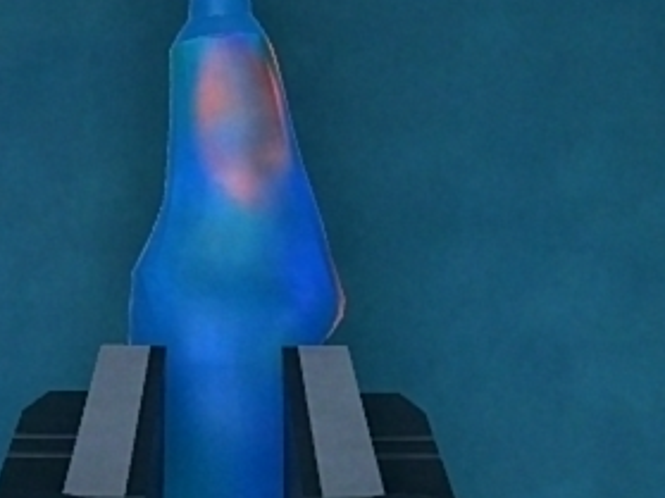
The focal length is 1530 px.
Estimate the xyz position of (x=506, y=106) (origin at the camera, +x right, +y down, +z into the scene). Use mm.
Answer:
(23, -19, 207)

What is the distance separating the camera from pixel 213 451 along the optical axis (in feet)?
0.50

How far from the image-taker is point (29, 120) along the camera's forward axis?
0.661 feet

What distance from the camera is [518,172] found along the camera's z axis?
0.20 m

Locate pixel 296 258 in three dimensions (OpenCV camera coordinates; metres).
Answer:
(-0.004, 0.001, 0.159)

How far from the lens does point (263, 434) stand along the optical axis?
152mm

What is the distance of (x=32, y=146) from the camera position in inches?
7.90

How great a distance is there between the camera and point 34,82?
0.20 metres

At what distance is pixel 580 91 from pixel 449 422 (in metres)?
0.05

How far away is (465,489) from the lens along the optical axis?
0.20m

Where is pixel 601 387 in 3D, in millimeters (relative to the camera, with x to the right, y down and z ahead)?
(34, 18, 201)

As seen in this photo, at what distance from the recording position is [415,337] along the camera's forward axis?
0.20m

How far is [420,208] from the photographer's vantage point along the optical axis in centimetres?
20.4
